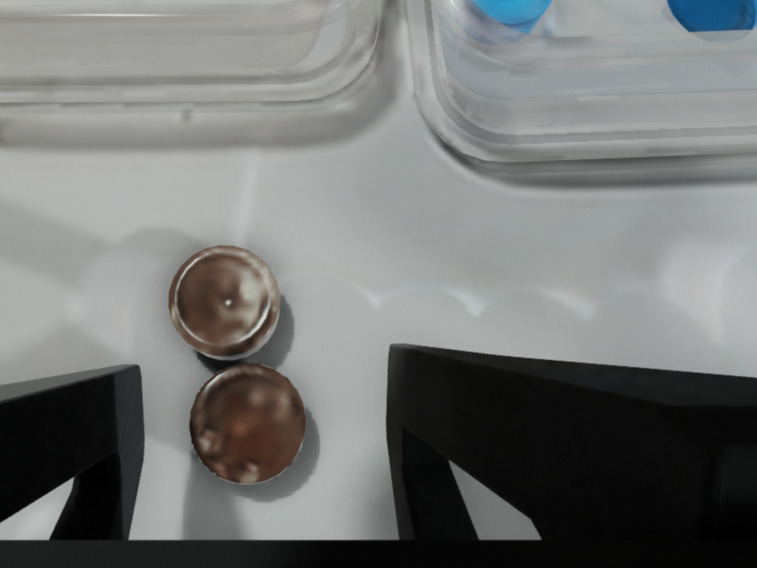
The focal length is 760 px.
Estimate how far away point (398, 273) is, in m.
0.146
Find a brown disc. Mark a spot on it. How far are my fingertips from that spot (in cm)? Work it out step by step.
Where the fingertips would meet: pixel (264, 397), depth ≈ 11.0 cm
Brown disc: pixel (232, 439), depth ≈ 12.5 cm
Forward = object depth − fingertip depth = 12.5 − 11.0 = 1.5 cm
Right of the fingertips ≈ -0.6 cm
Down from the fingertips ≈ 1.1 cm
Total distance = √(forward² + right² + down²) = √(1.5² + (-0.6)² + 1.1²) = 2.0 cm
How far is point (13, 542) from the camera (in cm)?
3.0
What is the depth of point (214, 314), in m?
0.132
